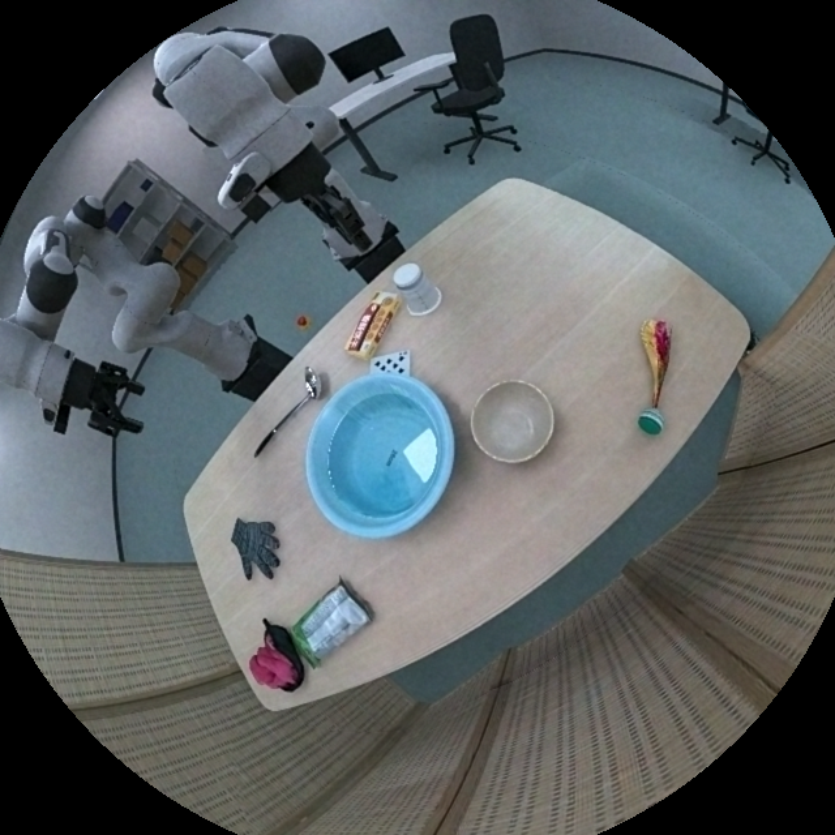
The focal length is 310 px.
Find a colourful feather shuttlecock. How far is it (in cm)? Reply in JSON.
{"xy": [660, 342], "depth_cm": 38.6}
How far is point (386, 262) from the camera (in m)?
0.769
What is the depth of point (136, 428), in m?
0.365
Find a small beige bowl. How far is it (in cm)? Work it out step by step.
Location: (514, 424)
Opposite edges: (482, 451), (541, 392)
Size in the image = sqrt((541 - 482)^2 + (451 - 392)^2) = 83 px
Physical size: about 11.8 cm
Distance = focal length * physical size / size in the image = 310 * 11.8 / 83 = 44.1 cm
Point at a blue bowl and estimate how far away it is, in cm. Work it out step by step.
Location: (397, 479)
Opposite edges: (380, 373), (380, 537)
Size in the image = 537 - 373 = 164 px
Physical size: about 25.5 cm
Distance = focal length * physical size / size in the image = 310 * 25.5 / 164 = 48.2 cm
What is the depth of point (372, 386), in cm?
51.2
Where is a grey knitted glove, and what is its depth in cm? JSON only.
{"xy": [257, 551], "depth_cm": 59.5}
